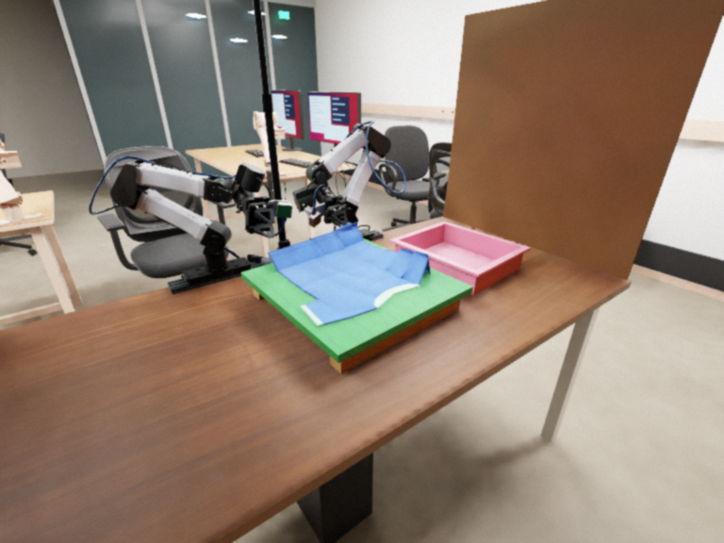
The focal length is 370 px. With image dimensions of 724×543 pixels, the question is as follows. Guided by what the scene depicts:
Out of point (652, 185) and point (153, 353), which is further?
point (652, 185)

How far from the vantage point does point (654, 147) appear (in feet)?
3.36

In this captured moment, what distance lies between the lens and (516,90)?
130.2 cm

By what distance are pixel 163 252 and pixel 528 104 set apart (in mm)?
1881

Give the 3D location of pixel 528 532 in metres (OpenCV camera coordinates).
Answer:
(0.539, 0.844, 1.191)

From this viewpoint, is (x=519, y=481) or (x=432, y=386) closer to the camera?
(x=432, y=386)

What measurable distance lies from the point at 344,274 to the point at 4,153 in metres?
1.44

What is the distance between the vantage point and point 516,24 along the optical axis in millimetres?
1245

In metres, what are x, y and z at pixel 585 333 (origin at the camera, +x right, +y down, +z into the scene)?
(0.761, 0.210, 1.250)

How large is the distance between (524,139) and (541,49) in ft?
0.92

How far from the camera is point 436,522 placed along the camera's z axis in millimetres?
1218

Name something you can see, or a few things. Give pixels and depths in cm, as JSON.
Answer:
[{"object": "board", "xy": [371, 332], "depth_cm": 79.5}]

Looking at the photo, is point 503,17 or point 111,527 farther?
point 503,17

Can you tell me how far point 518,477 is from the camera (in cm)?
135.9

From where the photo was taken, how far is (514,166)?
138.3 cm

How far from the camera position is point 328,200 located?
1218mm

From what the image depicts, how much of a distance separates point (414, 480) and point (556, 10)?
5.367ft

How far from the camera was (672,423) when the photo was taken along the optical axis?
5.169 ft
